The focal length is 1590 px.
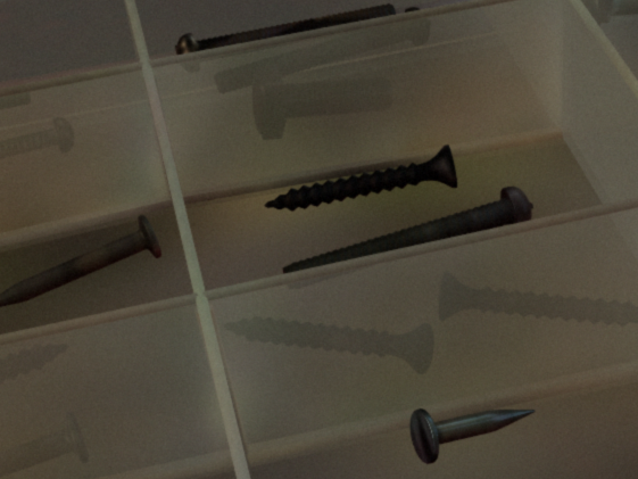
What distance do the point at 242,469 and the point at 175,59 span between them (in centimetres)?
7.8

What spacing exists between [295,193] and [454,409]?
0.156 ft

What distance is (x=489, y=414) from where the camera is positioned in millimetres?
183

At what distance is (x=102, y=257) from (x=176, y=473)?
41mm

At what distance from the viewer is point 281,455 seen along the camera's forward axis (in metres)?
0.186

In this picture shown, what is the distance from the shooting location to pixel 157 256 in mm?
216

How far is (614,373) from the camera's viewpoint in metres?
0.190

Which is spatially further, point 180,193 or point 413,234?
point 413,234

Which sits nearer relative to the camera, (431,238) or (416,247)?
(416,247)

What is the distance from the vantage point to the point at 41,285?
212 millimetres

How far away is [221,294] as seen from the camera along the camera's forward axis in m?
0.171

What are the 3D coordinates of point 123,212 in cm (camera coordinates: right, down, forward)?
(-2.8, -0.4, 22.7)

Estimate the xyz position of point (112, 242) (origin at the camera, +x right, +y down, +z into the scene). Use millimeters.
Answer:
(-28, 0, 215)

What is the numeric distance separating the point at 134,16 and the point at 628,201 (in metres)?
0.080

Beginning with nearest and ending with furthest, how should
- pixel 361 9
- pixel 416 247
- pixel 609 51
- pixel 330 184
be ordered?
pixel 416 247
pixel 609 51
pixel 330 184
pixel 361 9

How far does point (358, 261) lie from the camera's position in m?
0.173

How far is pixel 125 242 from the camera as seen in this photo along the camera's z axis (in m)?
0.215

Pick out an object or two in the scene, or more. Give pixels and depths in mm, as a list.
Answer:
- flat head nail (83,264): 214 mm
- black screw (354,186): 222 mm
- short pointed fastener (461,429): 182 mm
